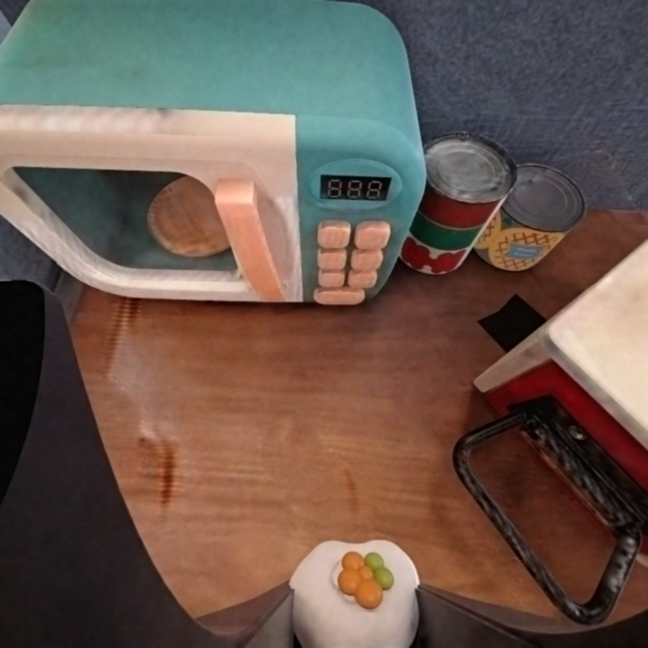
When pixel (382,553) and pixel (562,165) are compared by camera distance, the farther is pixel (562,165).
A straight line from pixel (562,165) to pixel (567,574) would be 0.285 meters long.
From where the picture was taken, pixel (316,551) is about 0.091 meters away.
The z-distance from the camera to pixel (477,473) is 0.223 meters.
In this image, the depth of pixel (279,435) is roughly 0.231 meters.
